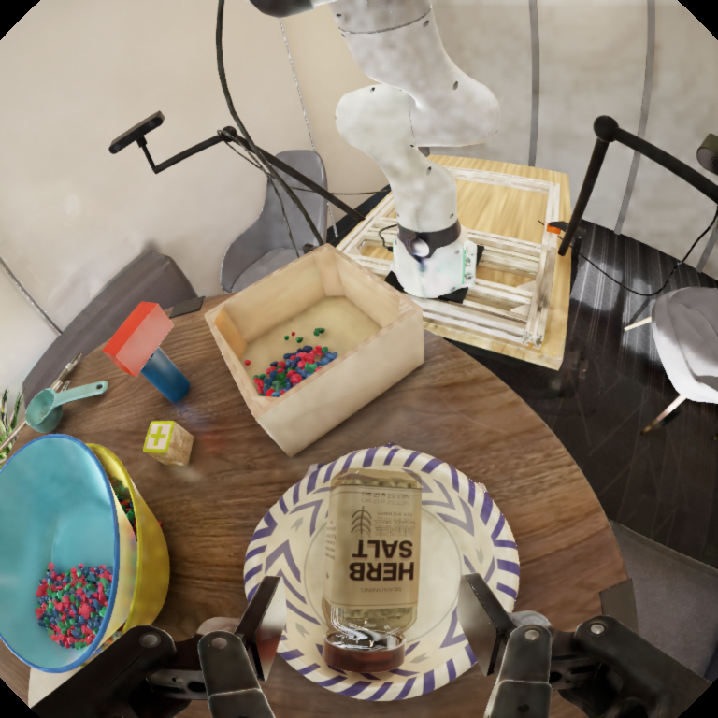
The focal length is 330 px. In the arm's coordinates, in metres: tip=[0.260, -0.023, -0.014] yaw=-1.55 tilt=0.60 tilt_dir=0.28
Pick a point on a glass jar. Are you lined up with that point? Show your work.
Glass jar: pixel (389, 595)
Spot straight below the gripper: (379, 588)
Error right in the picture ≈ 0.005 m
Error up in the picture ≈ -0.003 m
Picture right, in the arm's axes = (cos(yaw), sin(yaw)) = (cos(-1.55), sin(-1.55)) = (0.021, -1.000)
Picture up, in the arm's axes = (-sin(yaw), cos(yaw)) = (1.000, 0.021)
Move = error right * picture right + error up * picture up = 0.005 * (0.021, -1.000) + (-0.003) * (1.000, 0.021) = (-0.003, -0.005) m
Target = tip + move = (0.260, -0.023) + (-0.003, -0.005) = (0.257, -0.028) m
Length of the move = sqrt((-0.003)^2 + (-0.005)^2) = 0.006 m
Lined up (within 0.02 m)? 0.006 < 0.02, so yes
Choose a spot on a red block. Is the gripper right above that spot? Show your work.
Red block: pixel (123, 347)
Spot straight below the gripper: (379, 588)
Error right in the picture ≈ -0.198 m
Error up in the picture ≈ 0.151 m
Picture right, in the arm's axes = (cos(yaw), sin(yaw)) = (cos(-1.55), sin(-1.55)) = (0.021, -1.000)
Picture up, in the arm's axes = (-sin(yaw), cos(yaw)) = (1.000, 0.021)
Move = error right * picture right + error up * picture up = -0.198 * (0.021, -1.000) + 0.151 * (1.000, 0.021) = (0.147, 0.201) m
Target = tip + move = (0.260, -0.023) + (0.147, 0.201) = (0.407, 0.178) m
Length of the move = sqrt(0.147^2 + 0.201^2) = 0.249 m
Lined up (within 0.02 m)? 0.249 >= 0.02, so no
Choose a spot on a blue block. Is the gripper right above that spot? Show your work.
Blue block: pixel (178, 383)
Spot straight below the gripper: (379, 588)
Error right in the picture ≈ -0.192 m
Error up in the picture ≈ 0.162 m
Picture right, in the arm's axes = (cos(yaw), sin(yaw)) = (cos(-1.55), sin(-1.55)) = (0.021, -1.000)
Picture up, in the arm's axes = (-sin(yaw), cos(yaw)) = (1.000, 0.021)
Move = error right * picture right + error up * picture up = -0.192 * (0.021, -1.000) + 0.162 * (1.000, 0.021) = (0.158, 0.195) m
Target = tip + move = (0.260, -0.023) + (0.158, 0.195) = (0.418, 0.172) m
Length of the move = sqrt(0.158^2 + 0.195^2) = 0.251 m
Lined up (within 0.02 m)? 0.251 >= 0.02, so no
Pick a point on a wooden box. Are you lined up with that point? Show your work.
Wooden box: pixel (379, 341)
Spot straight below the gripper: (379, 588)
Error right in the picture ≈ 0.005 m
Error up in the picture ≈ 0.148 m
Picture right, in the arm's axes = (cos(yaw), sin(yaw)) = (cos(-1.55), sin(-1.55)) = (0.021, -1.000)
Picture up, in the arm's axes = (-sin(yaw), cos(yaw)) = (1.000, 0.021)
Move = error right * picture right + error up * picture up = 0.005 * (0.021, -1.000) + 0.148 * (1.000, 0.021) = (0.148, -0.002) m
Target = tip + move = (0.260, -0.023) + (0.148, -0.002) = (0.408, -0.025) m
Length of the move = sqrt(0.148^2 + (-0.002)^2) = 0.148 m
Lined up (within 0.02 m)? 0.148 >= 0.02, so no
